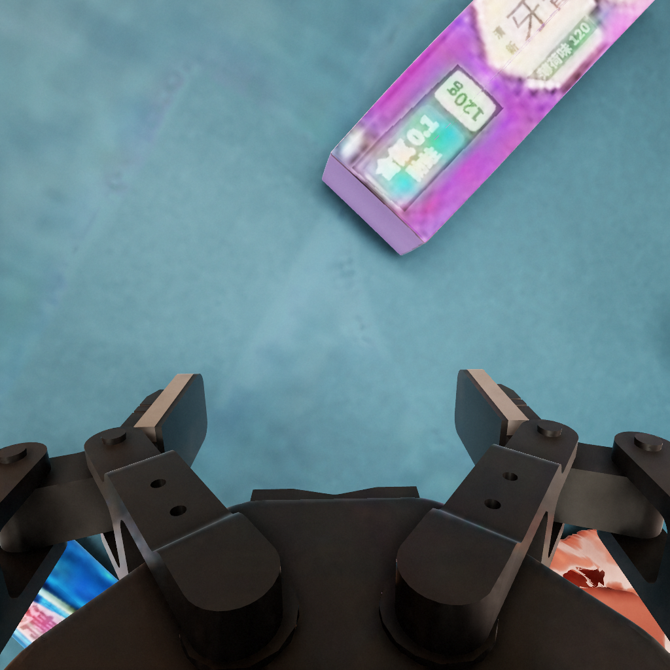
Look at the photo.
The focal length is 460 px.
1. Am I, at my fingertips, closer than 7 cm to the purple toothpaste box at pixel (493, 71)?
Nope.
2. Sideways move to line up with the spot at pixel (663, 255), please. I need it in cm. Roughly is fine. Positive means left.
-18
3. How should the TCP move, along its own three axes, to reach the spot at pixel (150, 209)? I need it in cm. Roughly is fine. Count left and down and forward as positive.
[8, -6, 8]
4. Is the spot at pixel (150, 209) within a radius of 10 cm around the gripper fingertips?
Nope.
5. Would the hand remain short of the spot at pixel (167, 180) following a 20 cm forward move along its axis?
Nope.
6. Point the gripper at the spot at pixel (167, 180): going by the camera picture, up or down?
up
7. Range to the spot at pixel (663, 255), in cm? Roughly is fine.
25
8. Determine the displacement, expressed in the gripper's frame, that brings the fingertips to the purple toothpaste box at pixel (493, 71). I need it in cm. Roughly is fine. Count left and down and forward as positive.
[-7, -11, 7]
